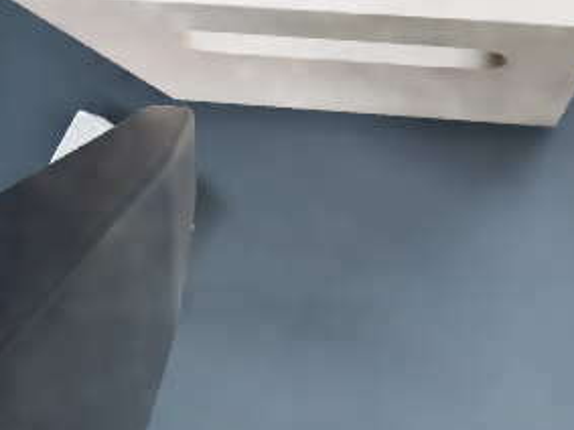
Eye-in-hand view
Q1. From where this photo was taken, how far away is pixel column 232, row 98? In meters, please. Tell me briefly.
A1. 0.357 m from the camera.

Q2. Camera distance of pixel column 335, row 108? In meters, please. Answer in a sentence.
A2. I'd say 0.358 m.

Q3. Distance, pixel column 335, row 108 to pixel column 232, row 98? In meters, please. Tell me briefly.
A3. Around 0.031 m, point to point.

